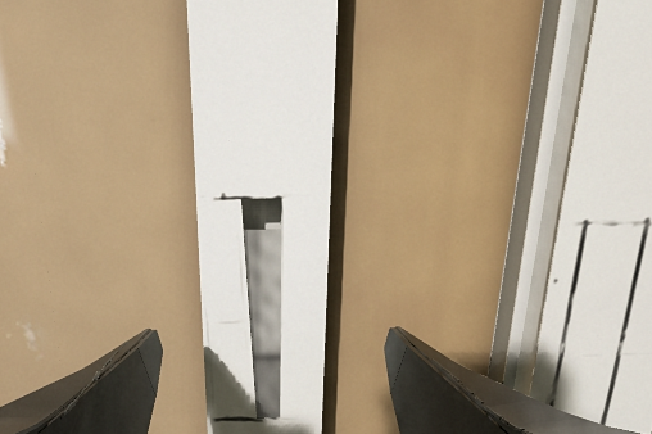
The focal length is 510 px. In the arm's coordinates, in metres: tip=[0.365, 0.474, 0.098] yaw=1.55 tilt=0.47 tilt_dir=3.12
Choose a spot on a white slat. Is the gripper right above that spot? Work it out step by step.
White slat: pixel (258, 108)
Spot straight below the gripper: (273, 281)
Gap right in the image ≈ -0.004 m
Gap up in the image ≈ 0.056 m
Image right, in the arm's axes = (cos(yaw), sin(yaw)) = (cos(1.55), sin(1.55)) = (0.021, 1.000)
Image up, in the arm's axes = (-sin(yaw), cos(yaw)) = (-1.000, 0.021)
Move = gap right · image right + gap up · image up = -0.004 · (0.021, 1.000) + 0.056 · (-1.000, 0.021) = (-0.056, -0.003) m
Target = tip + move = (0.365, 0.474) + (-0.056, -0.003) = (0.309, 0.471) m
Distance to move = √((-0.056)² + (-0.003)²) = 0.056 m
Lined up (within 0.02 m)? 0.056 ≥ 0.02, so no
